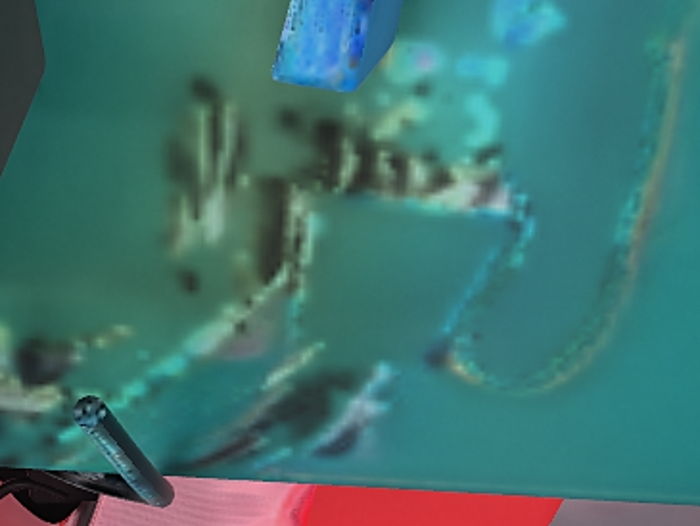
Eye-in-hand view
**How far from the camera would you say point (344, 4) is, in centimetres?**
~23.0 cm

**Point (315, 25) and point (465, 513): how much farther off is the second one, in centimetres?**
~48.1 cm

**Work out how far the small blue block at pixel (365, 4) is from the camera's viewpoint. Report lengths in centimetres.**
~23.0 cm

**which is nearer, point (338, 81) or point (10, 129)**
Point (10, 129)

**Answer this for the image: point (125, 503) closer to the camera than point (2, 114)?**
No

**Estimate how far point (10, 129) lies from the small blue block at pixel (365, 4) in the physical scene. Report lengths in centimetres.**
~15.0 cm

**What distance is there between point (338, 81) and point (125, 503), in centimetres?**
~37.0 cm

